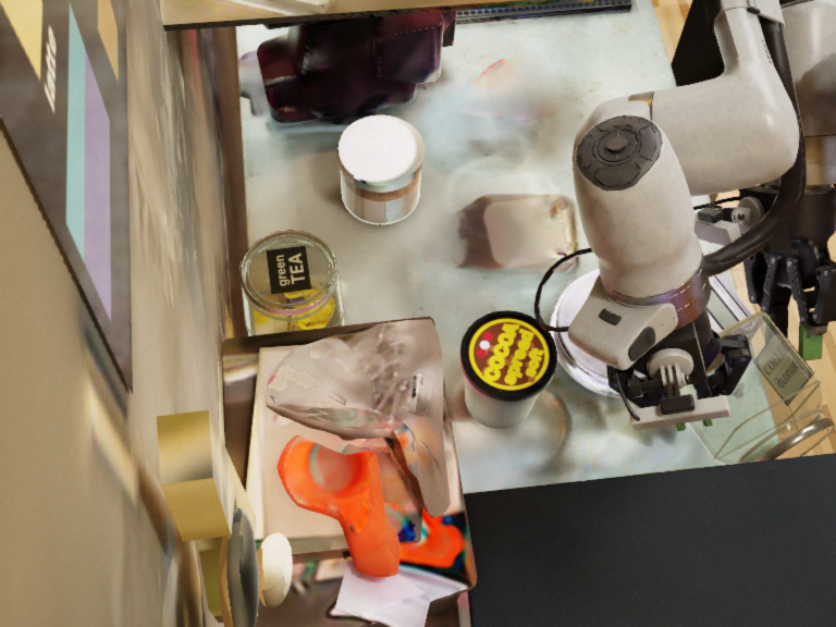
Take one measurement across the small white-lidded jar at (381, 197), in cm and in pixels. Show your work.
Real size ≈ 8.8 cm
Endpoints: (343, 198), (418, 197)
Size in the image = √((418 - 343)² + (198 - 197)²) = 75 px
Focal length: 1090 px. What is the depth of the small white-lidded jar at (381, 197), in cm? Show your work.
Distance from the camera = focal length × real size / size in the image = 1090 × 8.8 / 75 = 127.9 cm
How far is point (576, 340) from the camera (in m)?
0.944
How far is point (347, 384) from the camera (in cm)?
100.6
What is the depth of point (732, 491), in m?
1.014
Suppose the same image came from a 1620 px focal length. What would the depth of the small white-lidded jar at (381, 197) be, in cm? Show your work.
Distance from the camera = focal length × real size / size in the image = 1620 × 8.8 / 75 = 190.1 cm
